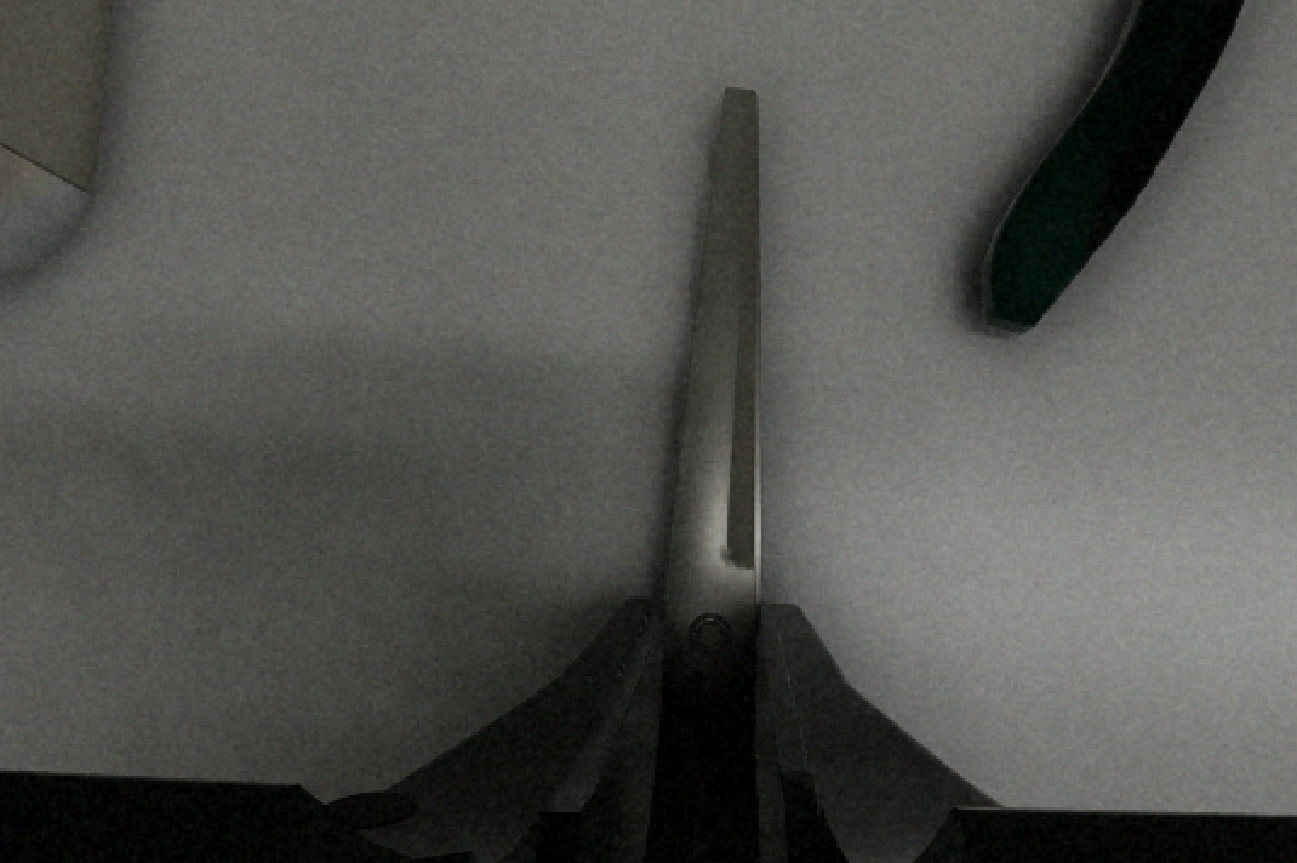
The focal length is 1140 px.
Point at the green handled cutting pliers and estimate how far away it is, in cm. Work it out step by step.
Location: (1196, 1)
Edges: (1076, 115), (1160, 162)
Apparent span = sqrt((1160 - 1076)^2 + (162 - 115)^2) = 96 px
Real span: about 1.2 cm
Depth = focal length * real span / apparent span = 1140 * 1.2 / 96 = 14.2 cm
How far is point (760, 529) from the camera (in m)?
0.15
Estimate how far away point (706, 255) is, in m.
0.15
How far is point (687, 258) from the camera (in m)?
0.16
